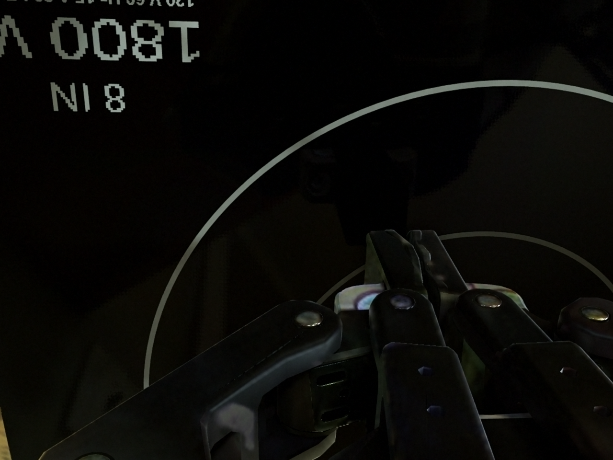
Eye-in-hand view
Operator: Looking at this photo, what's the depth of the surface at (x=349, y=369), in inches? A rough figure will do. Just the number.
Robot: 5
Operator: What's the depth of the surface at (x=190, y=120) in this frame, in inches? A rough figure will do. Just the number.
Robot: 6
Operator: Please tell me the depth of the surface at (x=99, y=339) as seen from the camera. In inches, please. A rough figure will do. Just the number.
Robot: 7
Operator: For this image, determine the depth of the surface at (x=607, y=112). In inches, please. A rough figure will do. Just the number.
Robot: 7
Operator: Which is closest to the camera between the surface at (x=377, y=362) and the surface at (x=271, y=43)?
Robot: surface at (x=377, y=362)
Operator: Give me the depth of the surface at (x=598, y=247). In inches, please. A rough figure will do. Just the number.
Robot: 7
